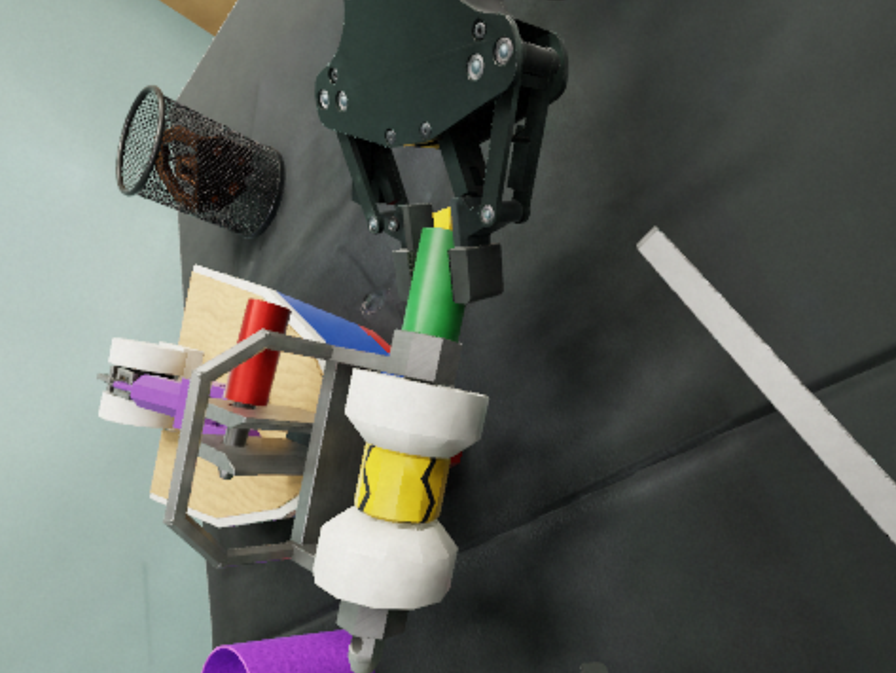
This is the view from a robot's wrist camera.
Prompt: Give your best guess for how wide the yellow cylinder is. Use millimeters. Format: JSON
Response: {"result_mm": 30}

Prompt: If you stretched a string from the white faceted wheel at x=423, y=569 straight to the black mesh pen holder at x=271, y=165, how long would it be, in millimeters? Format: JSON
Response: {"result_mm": 422}

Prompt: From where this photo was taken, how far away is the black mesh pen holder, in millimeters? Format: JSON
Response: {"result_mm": 455}

